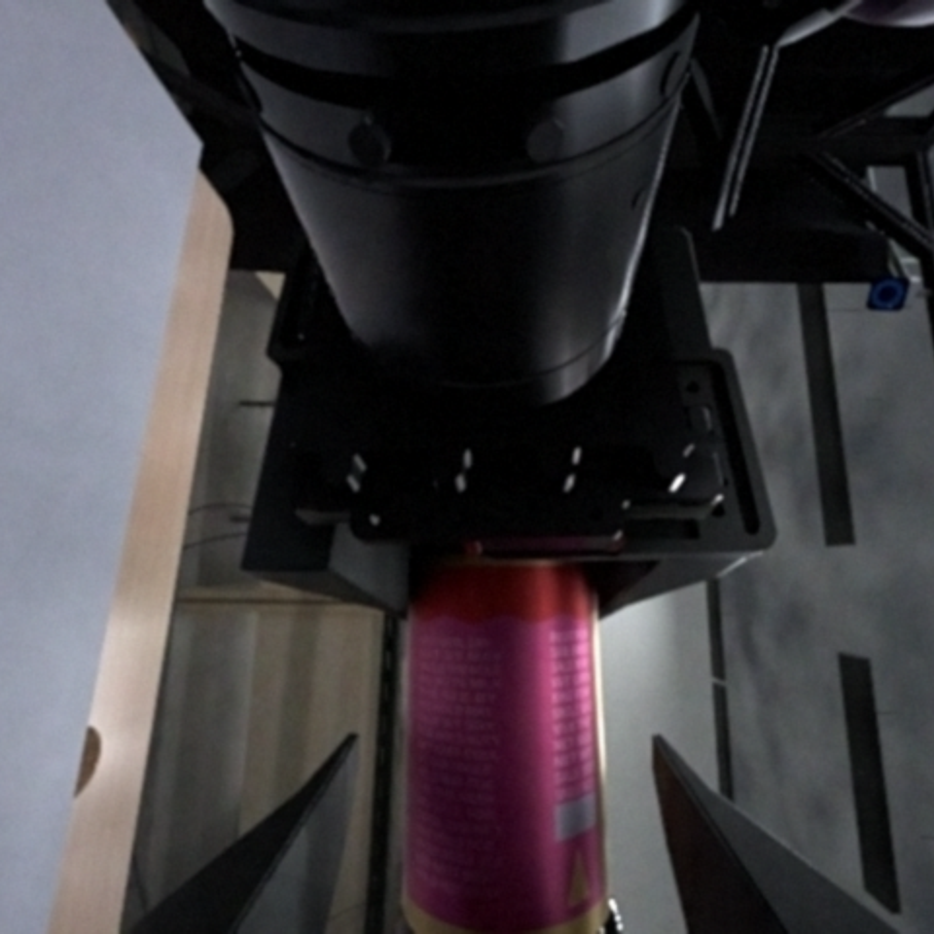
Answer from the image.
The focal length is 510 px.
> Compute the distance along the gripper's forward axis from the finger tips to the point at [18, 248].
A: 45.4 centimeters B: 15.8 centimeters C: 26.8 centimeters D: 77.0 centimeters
B
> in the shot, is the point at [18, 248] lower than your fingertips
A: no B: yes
A
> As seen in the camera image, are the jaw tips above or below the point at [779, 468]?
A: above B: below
B
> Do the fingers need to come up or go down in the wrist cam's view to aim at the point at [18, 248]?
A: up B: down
A
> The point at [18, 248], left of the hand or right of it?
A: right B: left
B
